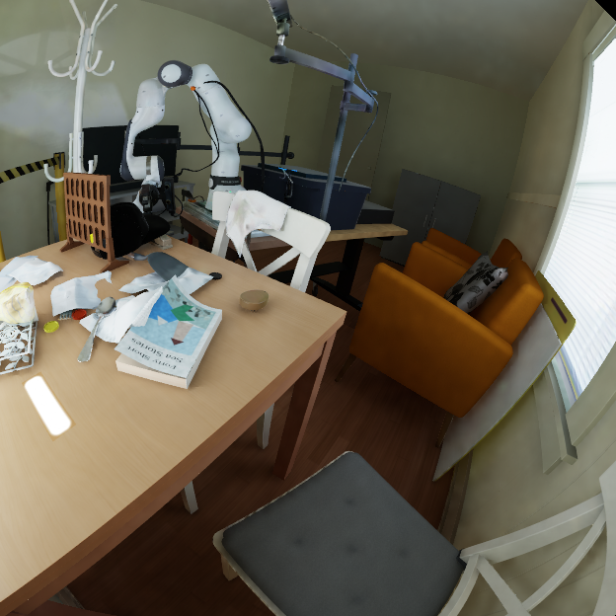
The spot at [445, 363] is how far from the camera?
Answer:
It's roughly 113.7 cm from the lens.
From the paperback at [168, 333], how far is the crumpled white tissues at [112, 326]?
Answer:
Just about 11.2 cm.
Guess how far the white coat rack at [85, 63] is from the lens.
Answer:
66.9 cm.
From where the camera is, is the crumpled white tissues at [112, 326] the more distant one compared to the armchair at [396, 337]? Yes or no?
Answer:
No.
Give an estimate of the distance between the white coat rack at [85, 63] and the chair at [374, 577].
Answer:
Around 175.6 cm.
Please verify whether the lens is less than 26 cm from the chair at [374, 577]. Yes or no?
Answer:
No.
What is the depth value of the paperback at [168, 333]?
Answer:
I'd say 47.1 cm.
